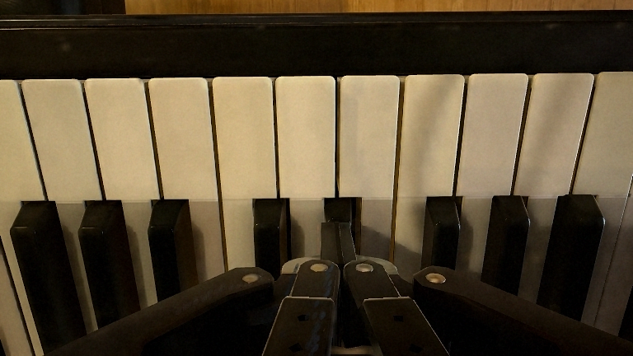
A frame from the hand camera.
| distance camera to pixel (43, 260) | 0.156 m |
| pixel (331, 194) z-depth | 0.156 m |
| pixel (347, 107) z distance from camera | 0.145 m |
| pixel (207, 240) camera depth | 0.163 m |
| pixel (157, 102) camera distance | 0.145 m |
